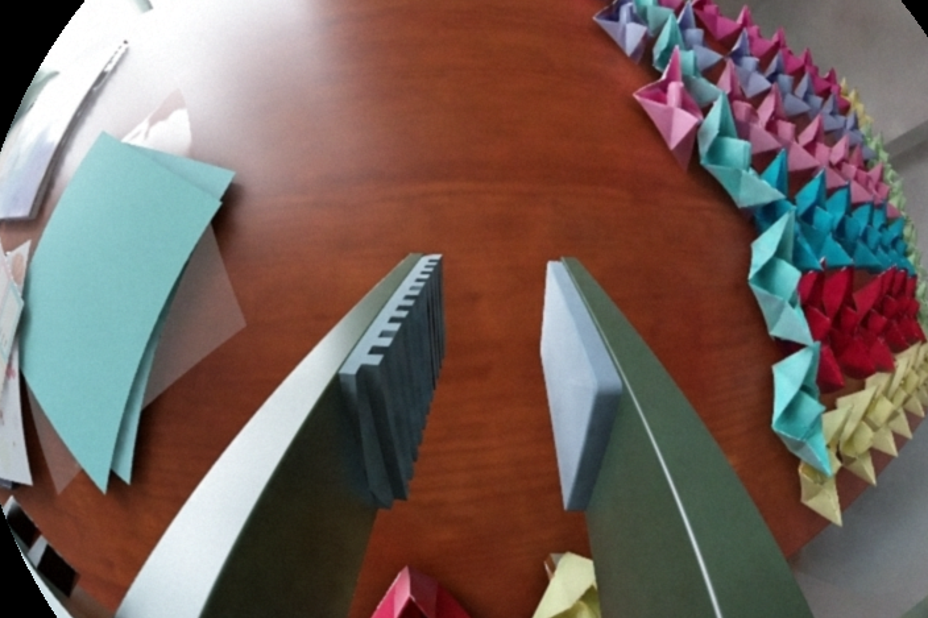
How far must the arm move sideways so the gripper is aligned with the clear plastic film at (194, 330)? In centimetres, please. Roughly is fine. Reply in plain English.
Answer:
Roughly 12 centimeters to the left.
How far must the arm move sideways so the gripper is aligned with the pink paper boat at (679, 136)? In centimetres, please. Roughly is fine. Reply in plain English.
Answer:
Roughly 9 centimeters to the right.
How far must the arm move sideways so the gripper is aligned with the light teal paper sheet at (133, 212)? In centimetres, please. Roughly is fine. Reply in plain English.
Answer:
Roughly 17 centimeters to the left.
How far must the arm move sideways so the gripper is aligned with the surface at (227, 189)? In centimetres, please. Roughly is fine. Reply in plain English.
Answer:
Roughly 12 centimeters to the left.
How far must the arm move sideways so the gripper is aligned with the surface at (376, 144)? In centimetres, please. Roughly is fine. Reply in plain English.
Answer:
Roughly 5 centimeters to the left.
How far must the arm move sideways so the gripper is aligned with the surface at (833, 389)? In centimetres, please. Roughly is fine. Reply in plain English.
Answer:
Roughly 19 centimeters to the right.
